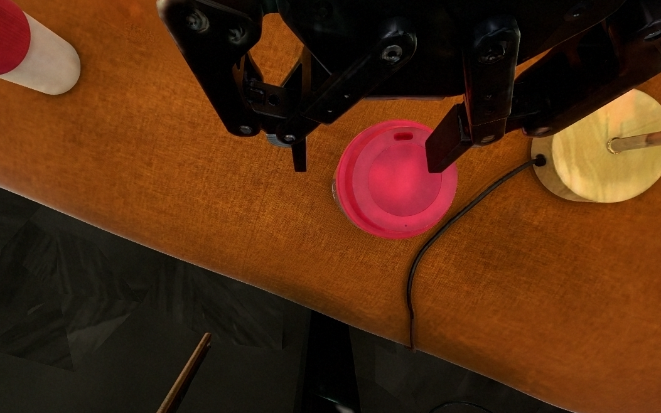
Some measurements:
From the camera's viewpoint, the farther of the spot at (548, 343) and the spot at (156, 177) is the spot at (548, 343).
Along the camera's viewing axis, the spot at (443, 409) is 86.2 cm out.
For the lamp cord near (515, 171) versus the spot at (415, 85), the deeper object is the lamp cord near (515, 171).
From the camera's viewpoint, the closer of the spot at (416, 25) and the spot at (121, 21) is the spot at (416, 25).
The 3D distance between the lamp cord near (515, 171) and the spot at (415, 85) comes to 27.7 cm.
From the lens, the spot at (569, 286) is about 34.9 cm away.
